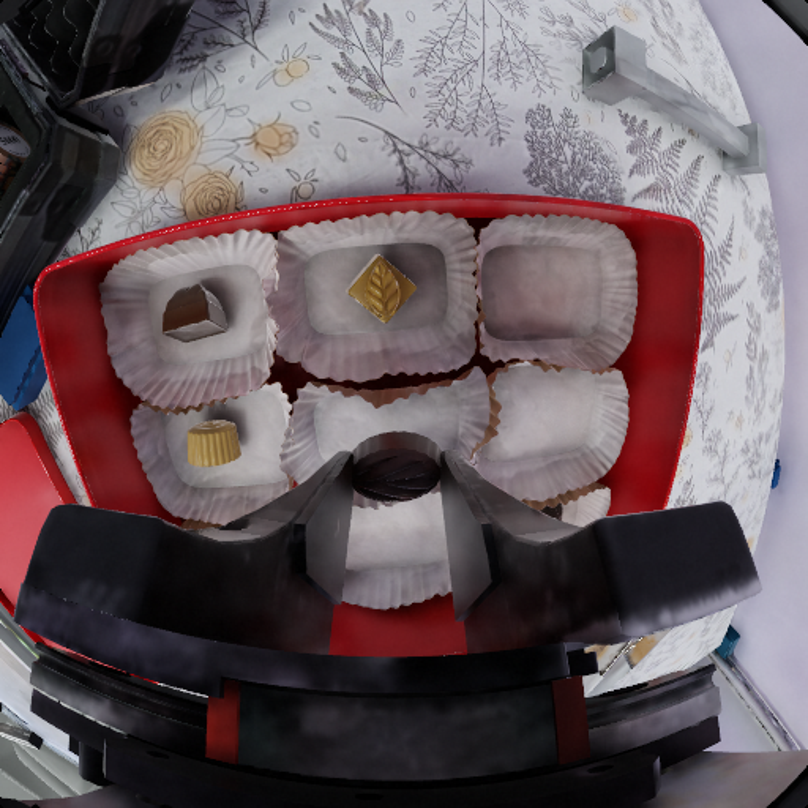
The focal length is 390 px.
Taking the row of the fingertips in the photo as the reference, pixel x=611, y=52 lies above it.
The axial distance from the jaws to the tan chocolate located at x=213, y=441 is 1 cm.
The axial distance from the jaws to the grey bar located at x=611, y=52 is 12 cm.
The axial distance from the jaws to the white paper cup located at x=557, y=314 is 7 cm.
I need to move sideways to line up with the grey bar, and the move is 10 cm right.
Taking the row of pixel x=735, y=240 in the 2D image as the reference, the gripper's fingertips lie below it.
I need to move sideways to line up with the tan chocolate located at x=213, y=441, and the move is 8 cm left.
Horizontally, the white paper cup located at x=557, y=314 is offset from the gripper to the right.
